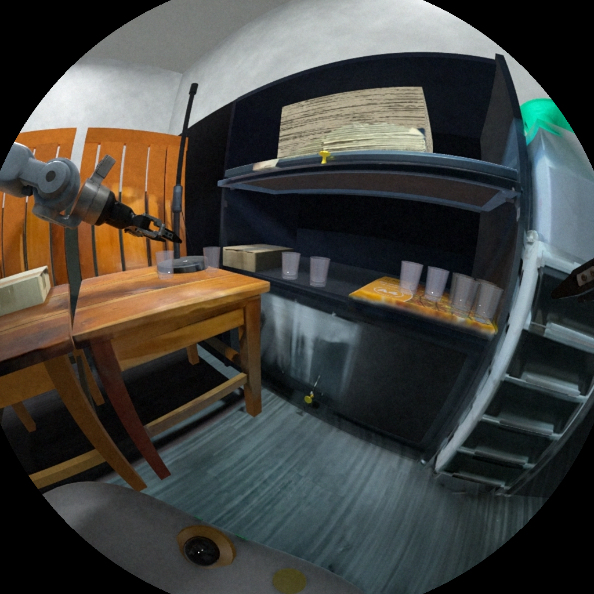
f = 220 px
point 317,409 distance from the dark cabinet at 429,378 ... 354 millimetres.
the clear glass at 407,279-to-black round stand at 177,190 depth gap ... 129 millimetres.
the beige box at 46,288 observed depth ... 305 millimetres.
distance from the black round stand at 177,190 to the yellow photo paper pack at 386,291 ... 658 millimetres.
